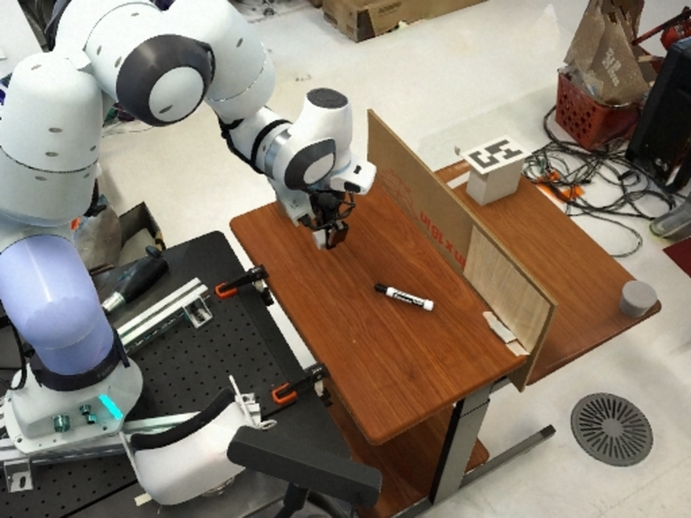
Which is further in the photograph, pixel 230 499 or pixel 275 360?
pixel 275 360

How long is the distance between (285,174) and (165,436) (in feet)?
1.45

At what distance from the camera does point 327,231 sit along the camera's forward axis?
134.7cm

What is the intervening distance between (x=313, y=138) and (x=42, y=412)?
0.60 meters

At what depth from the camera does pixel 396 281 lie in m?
1.40

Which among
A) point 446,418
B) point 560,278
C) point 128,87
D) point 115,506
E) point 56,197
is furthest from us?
point 446,418

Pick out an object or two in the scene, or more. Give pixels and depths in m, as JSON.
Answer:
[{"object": "light grey container", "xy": [643, 294], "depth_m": 1.468}, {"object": "headset", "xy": [193, 472], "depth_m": 1.016}, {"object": "black orange clamp", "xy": [313, 372], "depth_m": 1.237}, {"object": "brown cardboard panel", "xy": [529, 310], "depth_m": 1.248}, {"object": "masking tape", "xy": [501, 328], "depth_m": 1.329}, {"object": "tag block", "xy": [493, 167], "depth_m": 1.632}]

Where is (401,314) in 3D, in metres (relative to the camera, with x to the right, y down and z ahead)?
(0.109, 0.109, 1.351)

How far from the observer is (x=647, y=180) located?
108.36 inches

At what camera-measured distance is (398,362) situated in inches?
50.47

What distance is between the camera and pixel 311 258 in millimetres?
1441

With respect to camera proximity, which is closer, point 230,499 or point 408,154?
point 230,499

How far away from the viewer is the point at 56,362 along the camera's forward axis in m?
1.02

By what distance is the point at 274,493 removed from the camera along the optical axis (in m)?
1.14

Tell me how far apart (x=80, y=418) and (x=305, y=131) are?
1.929 feet

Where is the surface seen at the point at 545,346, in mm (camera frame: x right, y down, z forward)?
(420, 182, 1453)

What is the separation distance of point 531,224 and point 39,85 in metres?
1.22

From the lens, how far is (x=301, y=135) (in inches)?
43.93
